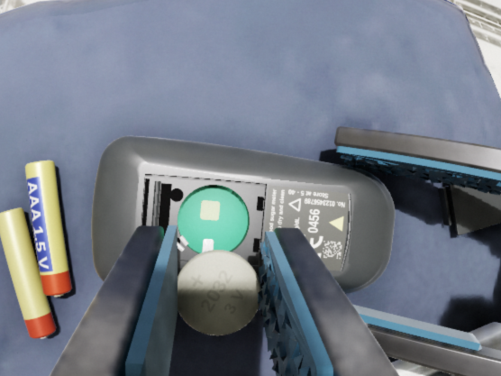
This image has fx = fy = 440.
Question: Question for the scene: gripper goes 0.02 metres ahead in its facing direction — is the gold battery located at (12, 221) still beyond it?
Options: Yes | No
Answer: Yes

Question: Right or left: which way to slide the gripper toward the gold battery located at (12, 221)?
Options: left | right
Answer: left

